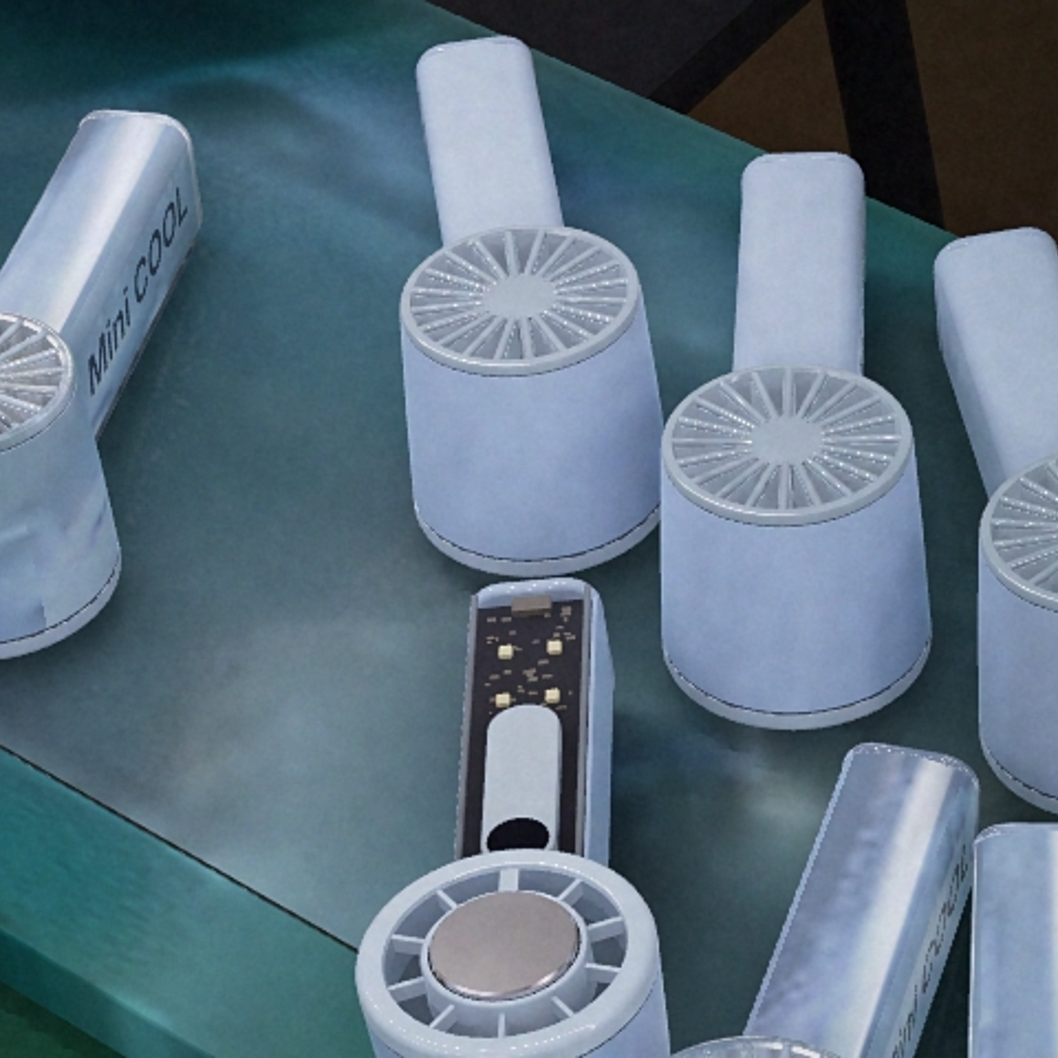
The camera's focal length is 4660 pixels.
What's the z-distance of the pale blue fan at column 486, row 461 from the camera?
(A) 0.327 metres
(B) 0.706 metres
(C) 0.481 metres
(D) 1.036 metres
D

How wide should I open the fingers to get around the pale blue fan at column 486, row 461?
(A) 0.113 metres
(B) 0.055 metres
B

